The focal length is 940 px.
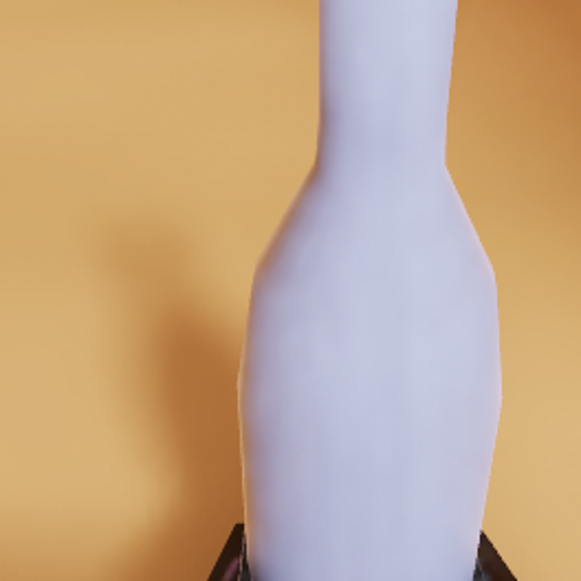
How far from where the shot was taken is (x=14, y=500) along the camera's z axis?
5.96 inches

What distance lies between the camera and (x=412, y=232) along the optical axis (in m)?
0.069

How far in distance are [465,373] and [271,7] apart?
0.236m

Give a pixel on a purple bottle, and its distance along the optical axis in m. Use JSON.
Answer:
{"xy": [370, 458], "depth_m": 0.076}

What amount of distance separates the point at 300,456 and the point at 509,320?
0.364 ft

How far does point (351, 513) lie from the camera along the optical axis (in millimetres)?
80

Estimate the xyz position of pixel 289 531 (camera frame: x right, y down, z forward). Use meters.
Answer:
(0.000, 0.021, 0.086)

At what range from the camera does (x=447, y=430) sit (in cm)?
7.7

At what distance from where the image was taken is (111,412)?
16.5cm

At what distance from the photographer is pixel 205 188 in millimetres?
215

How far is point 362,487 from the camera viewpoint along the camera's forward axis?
0.256 ft

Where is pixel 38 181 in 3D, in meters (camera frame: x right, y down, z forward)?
(-0.058, -0.026, 0.217)

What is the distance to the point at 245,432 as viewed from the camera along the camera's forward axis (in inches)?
3.35
